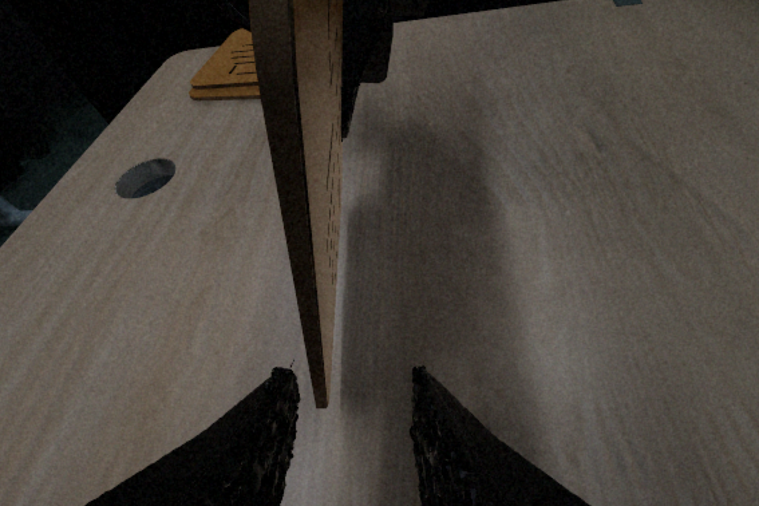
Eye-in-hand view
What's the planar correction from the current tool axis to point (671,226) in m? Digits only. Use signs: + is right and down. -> [+0.163, -0.012]
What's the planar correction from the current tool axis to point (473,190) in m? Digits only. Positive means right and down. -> [+0.071, -0.021]
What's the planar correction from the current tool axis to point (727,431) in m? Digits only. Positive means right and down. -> [+0.136, +0.038]
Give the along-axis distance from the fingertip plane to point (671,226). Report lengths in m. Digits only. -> 0.109
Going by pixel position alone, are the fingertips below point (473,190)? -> yes
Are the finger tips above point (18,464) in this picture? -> yes
